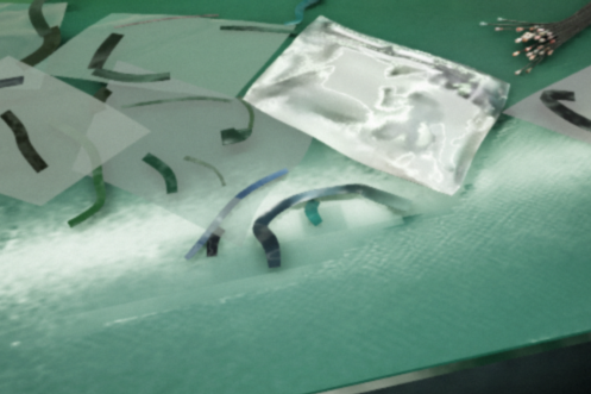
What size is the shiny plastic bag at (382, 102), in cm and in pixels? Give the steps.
Physical size ≈ 14.4 cm
Endpoints: (272, 63), (482, 139)
Apparent size = √((482 - 272)² + (139 - 63)²) = 223 px
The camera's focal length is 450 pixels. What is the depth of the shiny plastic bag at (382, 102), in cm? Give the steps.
Depth = focal length × physical size / apparent size = 450 × 14.4 / 223 = 29.1 cm
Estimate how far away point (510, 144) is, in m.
0.271
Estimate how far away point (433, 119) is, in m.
0.274
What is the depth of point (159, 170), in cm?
26.5
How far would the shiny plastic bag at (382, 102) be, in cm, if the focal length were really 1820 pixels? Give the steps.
Depth = focal length × physical size / apparent size = 1820 × 14.4 / 223 = 117.5 cm
